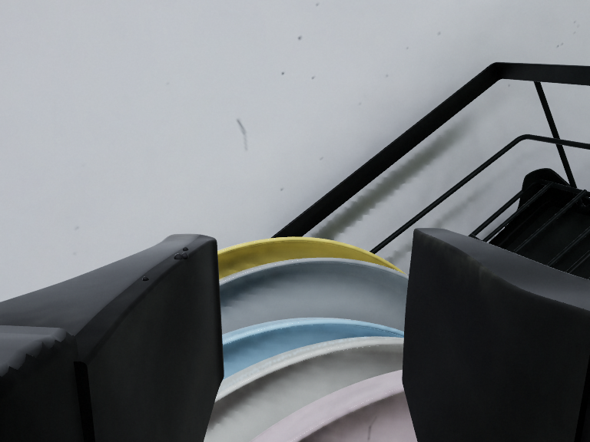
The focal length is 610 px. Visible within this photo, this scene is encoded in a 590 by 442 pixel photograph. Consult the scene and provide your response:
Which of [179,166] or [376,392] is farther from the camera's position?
[179,166]

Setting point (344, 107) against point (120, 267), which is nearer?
point (120, 267)

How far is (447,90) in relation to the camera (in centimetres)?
43.5

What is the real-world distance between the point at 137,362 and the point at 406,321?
0.149 feet

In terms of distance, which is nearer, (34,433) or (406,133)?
(34,433)

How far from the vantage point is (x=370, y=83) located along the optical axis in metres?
0.410

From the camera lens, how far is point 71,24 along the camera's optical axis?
13.06 inches

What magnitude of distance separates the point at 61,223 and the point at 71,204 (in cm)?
1.3

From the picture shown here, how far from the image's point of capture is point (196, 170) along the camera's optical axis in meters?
0.378

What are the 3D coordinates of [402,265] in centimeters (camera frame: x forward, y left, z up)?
(45.7, -8.1, -3.4)

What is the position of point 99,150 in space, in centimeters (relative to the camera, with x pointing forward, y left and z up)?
(35.3, 11.4, 4.1)

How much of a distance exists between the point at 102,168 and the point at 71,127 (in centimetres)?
2.9

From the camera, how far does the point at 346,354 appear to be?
0.185 meters

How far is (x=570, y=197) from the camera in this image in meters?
0.426

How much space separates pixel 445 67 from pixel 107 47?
0.229m

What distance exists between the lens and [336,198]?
0.382 meters

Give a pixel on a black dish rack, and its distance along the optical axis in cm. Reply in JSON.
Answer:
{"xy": [425, 126], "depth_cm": 39.2}

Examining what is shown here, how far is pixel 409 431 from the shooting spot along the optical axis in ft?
0.535
